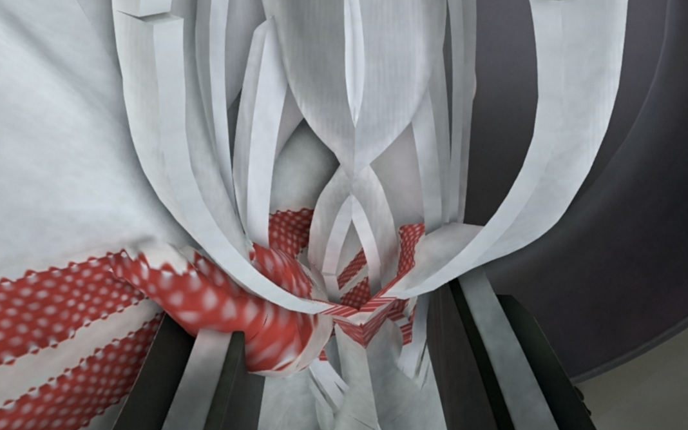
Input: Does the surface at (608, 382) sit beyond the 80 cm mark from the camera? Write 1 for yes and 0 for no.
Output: 1
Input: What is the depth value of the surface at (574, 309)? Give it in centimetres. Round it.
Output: Around 22 cm.
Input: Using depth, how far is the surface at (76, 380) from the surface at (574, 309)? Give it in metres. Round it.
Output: My estimate is 0.23 m.
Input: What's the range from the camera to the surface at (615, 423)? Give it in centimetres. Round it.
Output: Around 159 cm.
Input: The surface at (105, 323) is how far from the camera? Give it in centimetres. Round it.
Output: 6 cm, roughly.
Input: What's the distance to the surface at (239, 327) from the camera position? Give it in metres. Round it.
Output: Around 0.06 m.
